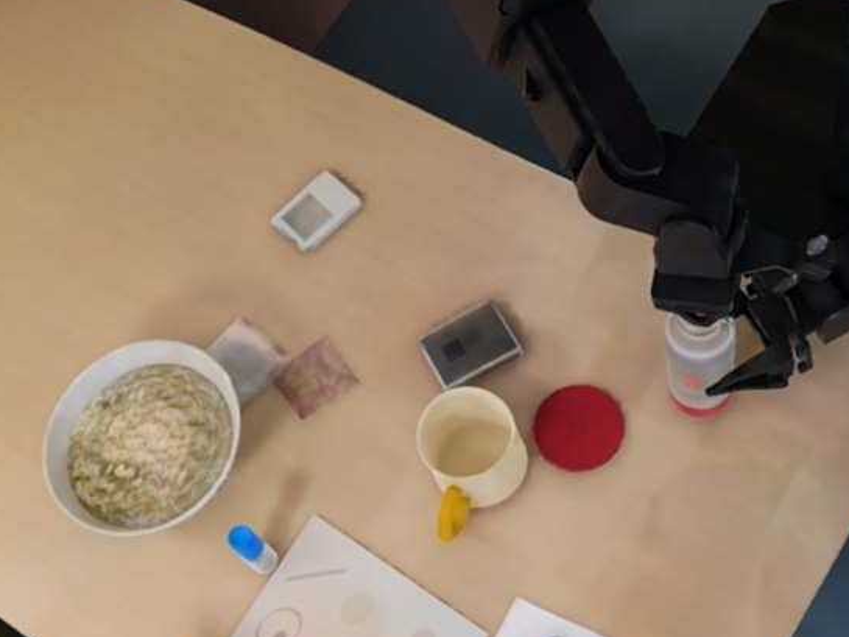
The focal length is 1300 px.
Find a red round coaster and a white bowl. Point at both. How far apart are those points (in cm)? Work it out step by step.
Red round coaster: at (556, 427), depth ≈ 132.1 cm
White bowl: at (167, 452), depth ≈ 129.7 cm
Offset in the image plane ≈ 39.0 cm
Depth offset = 132.1 - 129.7 = 2.4 cm
Total distance = √(offset in the image plane² + depth offset²) = √(39.0² + 2.4²) = 39.1 cm
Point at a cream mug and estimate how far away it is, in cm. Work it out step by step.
Location: (452, 447)
Edges: (458, 387), (484, 505)
Apparent size = √((484 - 458)² + (505 - 387)²) = 121 px
True size ≈ 12.0 cm
Depth = focal length × true size / apparent size = 1300 × 12.0 / 121 = 128.9 cm
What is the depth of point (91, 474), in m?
1.306
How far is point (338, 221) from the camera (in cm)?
147.5
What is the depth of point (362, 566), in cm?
129.3
